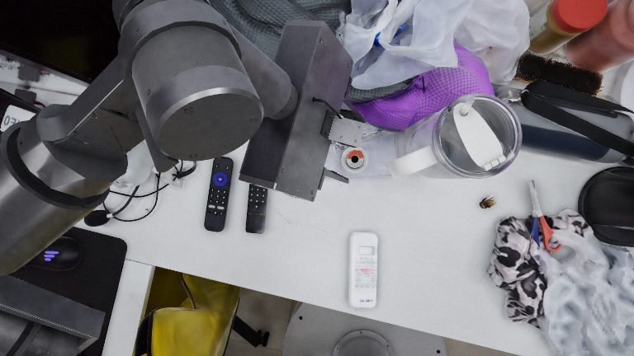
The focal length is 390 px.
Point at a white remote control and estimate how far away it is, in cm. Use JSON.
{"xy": [367, 280], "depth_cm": 71.2}
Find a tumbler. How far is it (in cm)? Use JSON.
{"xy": [475, 149], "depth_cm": 46.5}
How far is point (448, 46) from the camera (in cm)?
52.7
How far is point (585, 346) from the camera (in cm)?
64.1
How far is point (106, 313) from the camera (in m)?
0.752
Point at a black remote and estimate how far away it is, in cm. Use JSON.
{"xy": [222, 171], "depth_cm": 72.7}
